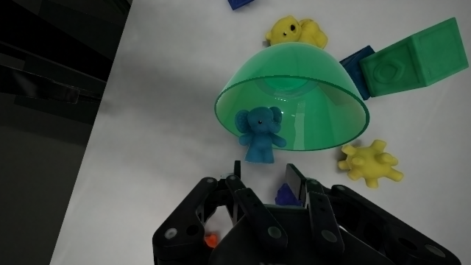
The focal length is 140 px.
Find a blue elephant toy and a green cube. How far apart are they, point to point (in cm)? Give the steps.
Blue elephant toy: pixel (260, 144), depth ~ 19.6 cm
Green cube: pixel (407, 64), depth ~ 14.6 cm
Offset across the image ~ 17.2 cm
Depth offset = 19.6 - 14.6 = 5.0 cm
Distance = sqrt(offset across the image**2 + depth offset**2) = sqrt(17.2**2 + 5.0**2) = 17.9 cm
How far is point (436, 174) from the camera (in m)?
0.27
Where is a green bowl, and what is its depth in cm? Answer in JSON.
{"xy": [330, 112], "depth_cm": 17.3}
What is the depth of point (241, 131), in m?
0.21
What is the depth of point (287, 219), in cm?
7.9
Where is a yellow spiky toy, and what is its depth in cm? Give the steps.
Pixel: (363, 165)
Edge pixels: (364, 146), (376, 188)
Apparent size = sqrt((376 - 364)**2 + (188 - 146)**2) = 44 px
Real size ~ 6.4 cm
Depth = focal length * real size / apparent size = 140 * 6.4 / 44 = 20.4 cm
